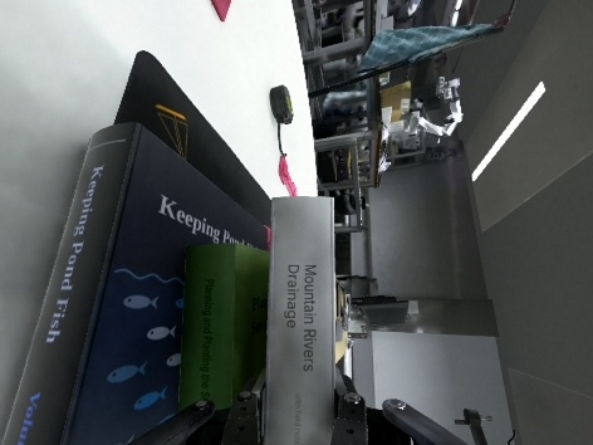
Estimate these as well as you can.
Relative to the jaws and in their own frame, the point at (180,15) is 0.136 meters left, 0.360 meters up and 0.060 meters forward.
Relative to the jaws and in their own frame, the point at (155,65) is 0.140 meters left, 0.270 meters up and 0.033 meters forward.
Relative to the jaws and in their own frame, the point at (240,288) is 0.046 meters left, 0.061 meters up and 0.013 meters forward.
